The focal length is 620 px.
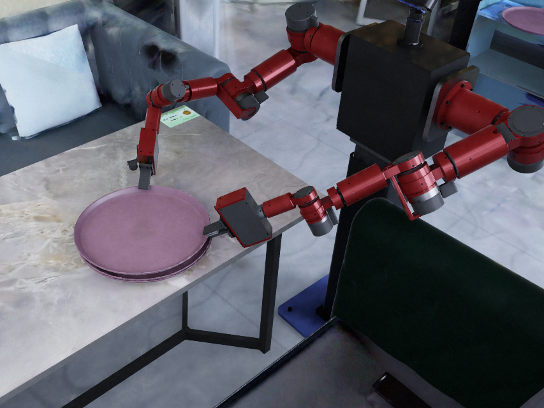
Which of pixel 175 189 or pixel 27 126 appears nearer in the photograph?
pixel 175 189

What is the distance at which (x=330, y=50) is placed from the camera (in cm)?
188.5

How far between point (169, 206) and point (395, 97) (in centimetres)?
69.7

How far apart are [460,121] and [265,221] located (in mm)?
580

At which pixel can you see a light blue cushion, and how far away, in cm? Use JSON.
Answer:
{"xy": [41, 101], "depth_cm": 243.9}

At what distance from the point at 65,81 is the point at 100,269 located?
123.4cm

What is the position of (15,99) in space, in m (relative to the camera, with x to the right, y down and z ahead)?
(-0.996, -0.405, 2.390)

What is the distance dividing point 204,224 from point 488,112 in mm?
795

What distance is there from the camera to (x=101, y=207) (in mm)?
1691

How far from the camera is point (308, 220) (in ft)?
5.05

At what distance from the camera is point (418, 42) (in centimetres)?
171.3

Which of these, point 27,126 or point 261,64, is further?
point 27,126

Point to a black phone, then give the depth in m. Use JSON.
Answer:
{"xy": [396, 400], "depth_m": 1.648}

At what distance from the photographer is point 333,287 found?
2.30 m

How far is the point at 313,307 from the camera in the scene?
96.76 inches

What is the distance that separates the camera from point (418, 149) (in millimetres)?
1779

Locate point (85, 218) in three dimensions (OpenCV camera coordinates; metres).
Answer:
(-0.499, 0.040, 1.644)

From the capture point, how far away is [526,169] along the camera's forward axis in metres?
1.59

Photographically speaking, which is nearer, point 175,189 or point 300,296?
point 175,189

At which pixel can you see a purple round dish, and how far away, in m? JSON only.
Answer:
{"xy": [148, 220], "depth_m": 1.656}
